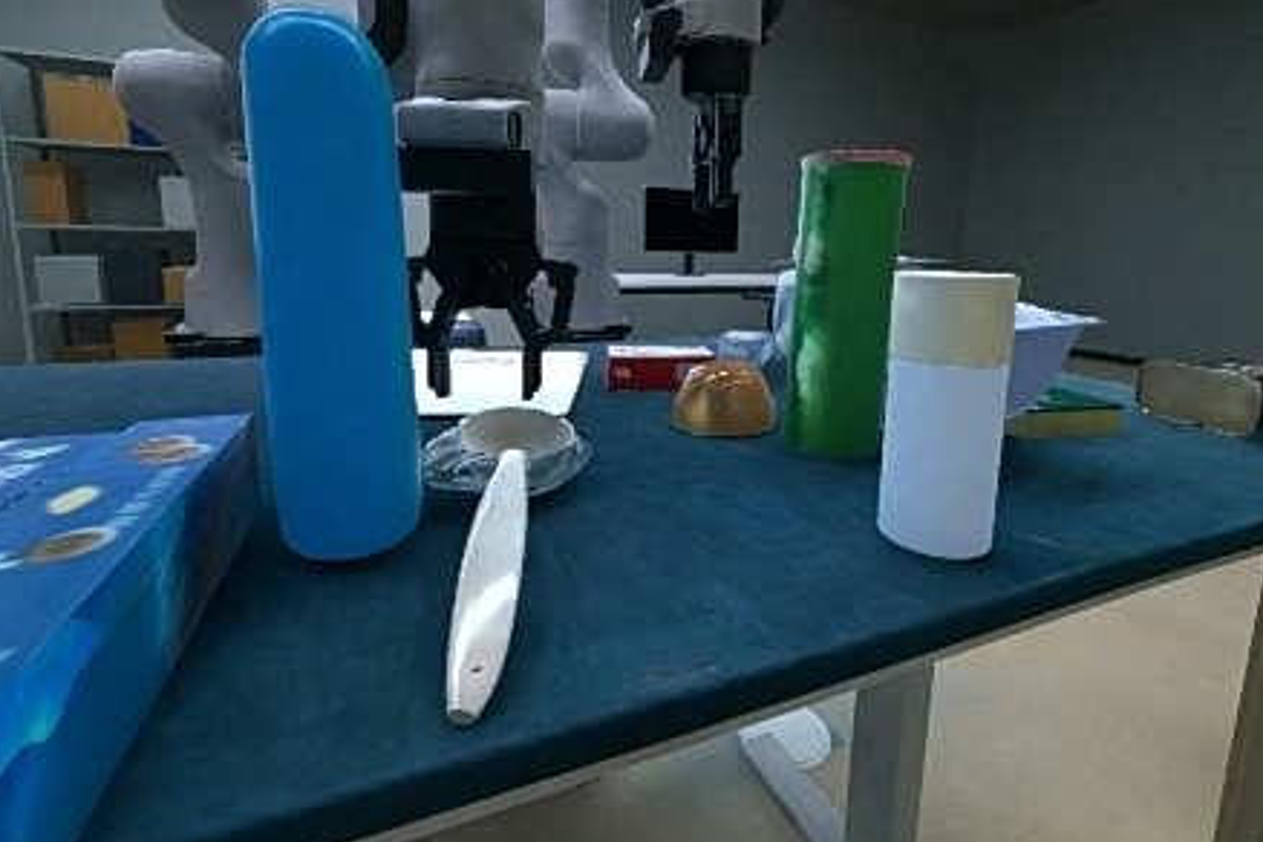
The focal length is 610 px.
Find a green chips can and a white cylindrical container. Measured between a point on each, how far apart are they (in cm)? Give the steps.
Green chips can: at (854, 214), depth ≈ 39.5 cm
White cylindrical container: at (947, 514), depth ≈ 28.3 cm
Offset in the image plane ≈ 16.2 cm
Depth offset = 39.5 − 28.3 = 11.2 cm
Total distance = √(offset in the image plane² + depth offset²) = √(16.2² + 11.2²) = 19.7 cm
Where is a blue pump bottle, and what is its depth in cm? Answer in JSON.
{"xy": [330, 419], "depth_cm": 25.6}
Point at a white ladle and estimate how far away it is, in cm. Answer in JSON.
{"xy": [503, 436], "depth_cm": 38.7}
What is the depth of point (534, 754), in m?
0.180
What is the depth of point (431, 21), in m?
0.390
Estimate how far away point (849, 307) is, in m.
0.405
